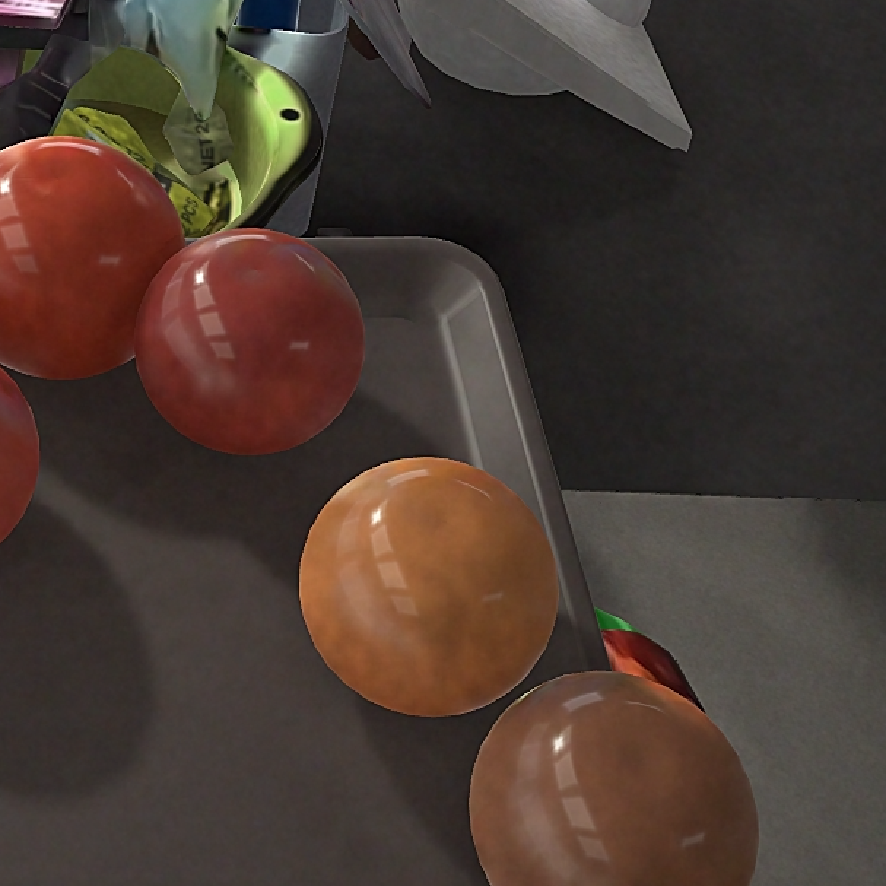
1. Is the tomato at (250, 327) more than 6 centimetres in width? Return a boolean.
false
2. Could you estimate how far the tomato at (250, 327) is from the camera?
Roughly 22.8 centimetres.
